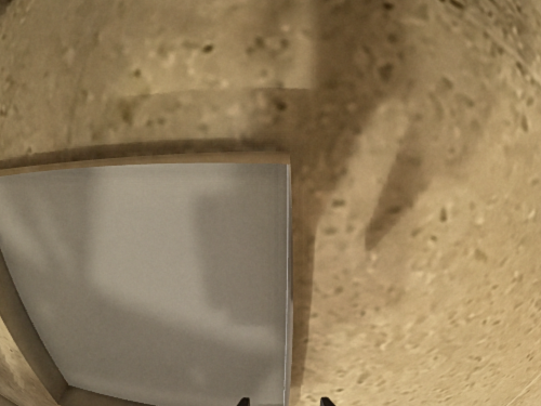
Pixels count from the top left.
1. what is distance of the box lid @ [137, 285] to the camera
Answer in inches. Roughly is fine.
6 inches.
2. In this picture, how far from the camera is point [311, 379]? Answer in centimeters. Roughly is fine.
18 centimeters.
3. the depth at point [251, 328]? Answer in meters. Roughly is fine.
0.17 meters.
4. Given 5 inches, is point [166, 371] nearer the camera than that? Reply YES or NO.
NO.
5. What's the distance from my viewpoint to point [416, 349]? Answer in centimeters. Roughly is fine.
17 centimeters.
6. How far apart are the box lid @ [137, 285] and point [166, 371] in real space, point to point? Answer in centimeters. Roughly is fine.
8 centimeters.
